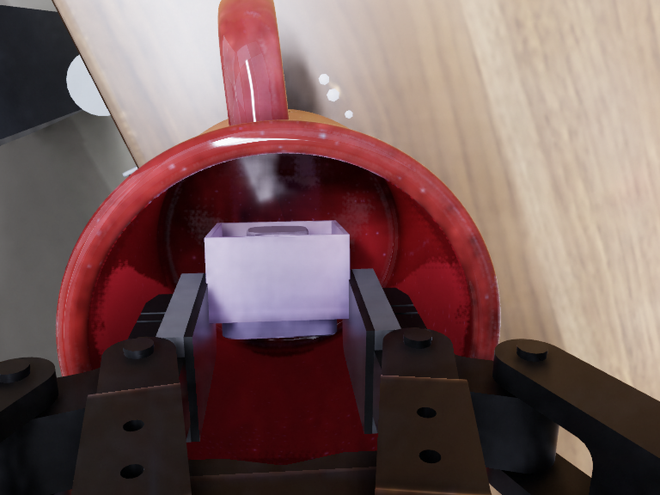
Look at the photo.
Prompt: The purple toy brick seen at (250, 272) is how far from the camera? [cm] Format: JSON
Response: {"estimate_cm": 14.0}

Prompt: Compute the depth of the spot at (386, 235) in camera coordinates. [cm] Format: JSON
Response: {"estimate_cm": 20.6}

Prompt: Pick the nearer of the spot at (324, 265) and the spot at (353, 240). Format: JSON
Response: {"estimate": "spot at (324, 265)"}

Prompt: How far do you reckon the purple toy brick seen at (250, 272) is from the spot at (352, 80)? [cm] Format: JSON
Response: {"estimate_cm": 8.3}

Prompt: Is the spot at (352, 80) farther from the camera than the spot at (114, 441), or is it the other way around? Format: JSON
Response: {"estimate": "spot at (352, 80)"}

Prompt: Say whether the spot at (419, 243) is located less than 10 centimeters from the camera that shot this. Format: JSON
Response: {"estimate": false}

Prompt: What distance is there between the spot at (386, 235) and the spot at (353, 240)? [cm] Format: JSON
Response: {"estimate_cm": 1.1}

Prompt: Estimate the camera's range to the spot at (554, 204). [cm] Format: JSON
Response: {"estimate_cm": 21.4}

